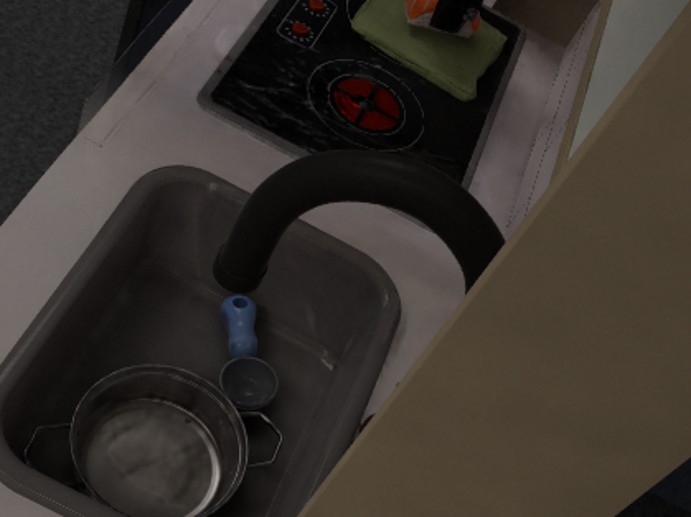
Query: How far into the scene is the orange salmon sushi toy at pixel (424, 9), counting from the camera?
Result: 81.0 cm.
Query: Which sits in front relative to the camera, the silver metal pot at pixel (142, 453) or point (469, 417)?
Result: Point (469, 417).
Query: Does the gap between the lens and point (482, 507) exceed 27 cm? True or false?
Result: True.
Query: Between point (239, 387) and point (78, 104), what's closest to the camera?
Result: Point (239, 387).
Query: Which has the larger distance to the camera, point (403, 313) or point (622, 84)?
Result: Point (403, 313).
Query: I need the actual distance from the silver metal pot at pixel (142, 453) to the orange salmon sushi toy at pixel (424, 9), not the on-screen one.
Result: 40.5 cm.
